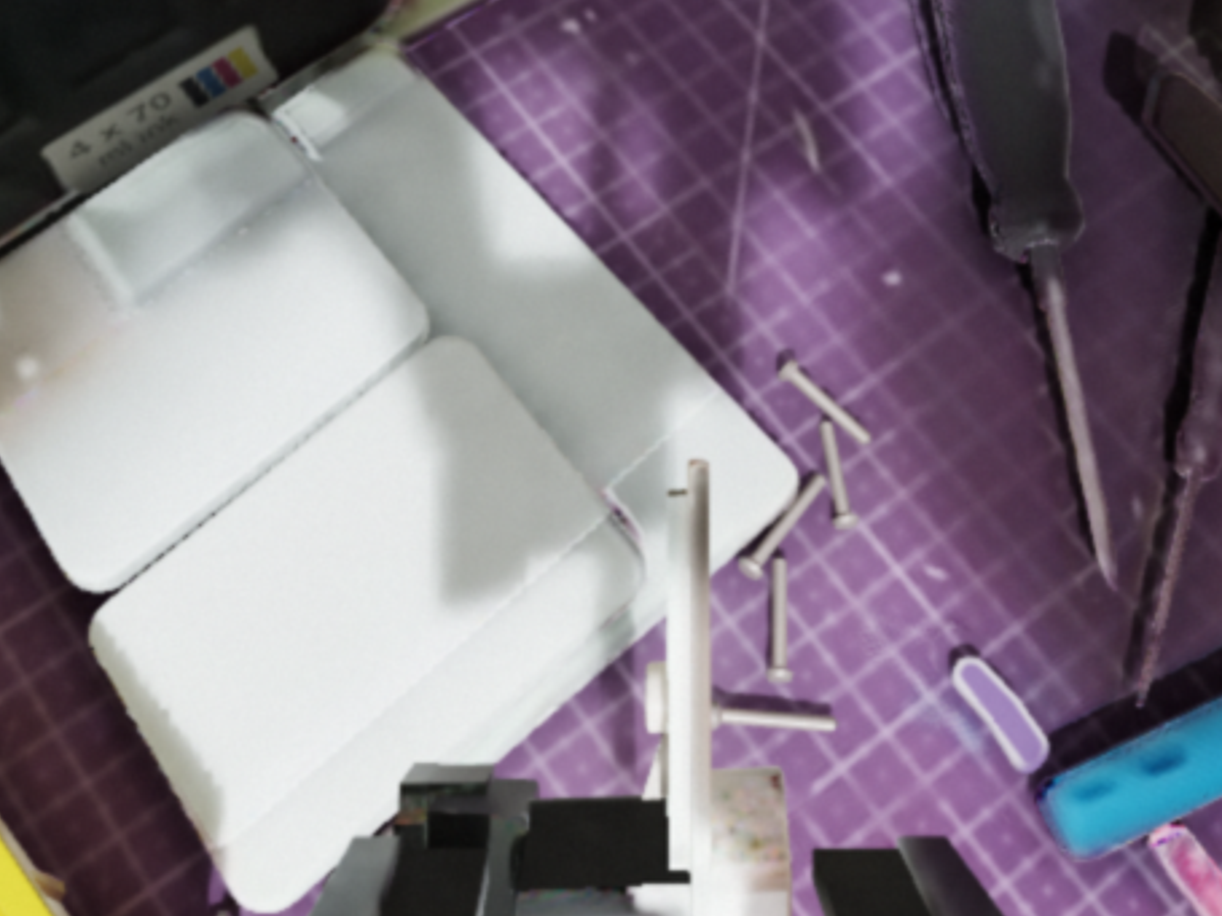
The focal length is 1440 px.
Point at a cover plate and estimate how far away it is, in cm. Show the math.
Location: (361, 672)
Opposite edges: (166, 779), (563, 456)
Apparent size = √((563 − 166)² + (779 − 456)²) = 512 px
Actual size ≈ 7.9 cm
Depth = focal length × actual size / apparent size = 1440 × 7.9 / 512 = 22.2 cm
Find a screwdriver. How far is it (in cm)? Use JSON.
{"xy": [1000, 44], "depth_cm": 26.4}
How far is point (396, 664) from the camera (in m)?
0.225
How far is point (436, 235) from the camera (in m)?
0.260
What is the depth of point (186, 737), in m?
0.219
